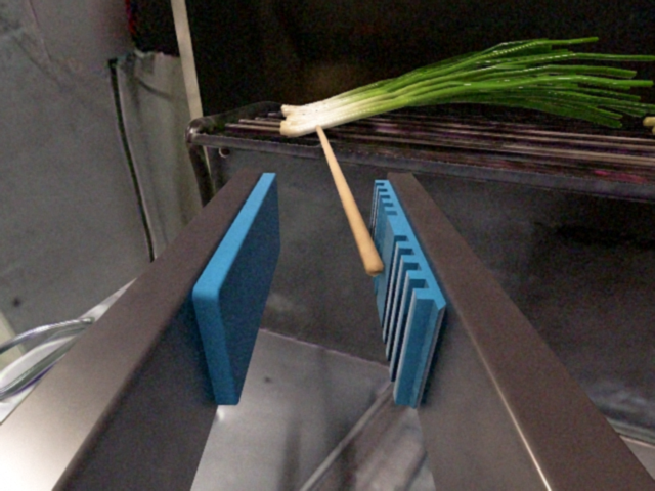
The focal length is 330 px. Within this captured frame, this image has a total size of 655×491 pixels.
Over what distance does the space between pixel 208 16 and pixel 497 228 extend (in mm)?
395

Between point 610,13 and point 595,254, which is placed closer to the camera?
point 595,254

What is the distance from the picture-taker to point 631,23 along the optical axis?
1.547 ft

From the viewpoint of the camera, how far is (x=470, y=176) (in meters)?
0.166

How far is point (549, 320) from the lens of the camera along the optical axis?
0.210m

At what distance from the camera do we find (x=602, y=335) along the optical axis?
0.663ft

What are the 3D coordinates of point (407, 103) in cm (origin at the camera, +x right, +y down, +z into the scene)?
(4.3, -7.6, 17.5)

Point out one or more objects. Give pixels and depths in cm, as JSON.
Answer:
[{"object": "green onion skewer", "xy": [522, 81], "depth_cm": 15.1}]

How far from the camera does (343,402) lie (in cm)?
24.8

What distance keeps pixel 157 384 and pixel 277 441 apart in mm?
227

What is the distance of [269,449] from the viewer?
8.55 inches

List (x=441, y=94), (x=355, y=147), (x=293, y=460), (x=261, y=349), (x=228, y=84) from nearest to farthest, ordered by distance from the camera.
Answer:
(x=441, y=94)
(x=293, y=460)
(x=261, y=349)
(x=355, y=147)
(x=228, y=84)

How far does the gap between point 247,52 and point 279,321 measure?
1.265 feet

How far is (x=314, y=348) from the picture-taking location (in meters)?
0.294

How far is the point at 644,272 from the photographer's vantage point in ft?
0.588

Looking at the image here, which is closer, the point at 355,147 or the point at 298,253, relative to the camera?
the point at 298,253

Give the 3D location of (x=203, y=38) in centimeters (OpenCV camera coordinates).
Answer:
(-14.3, -23.9, 37.5)

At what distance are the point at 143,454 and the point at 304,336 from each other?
10.74 inches
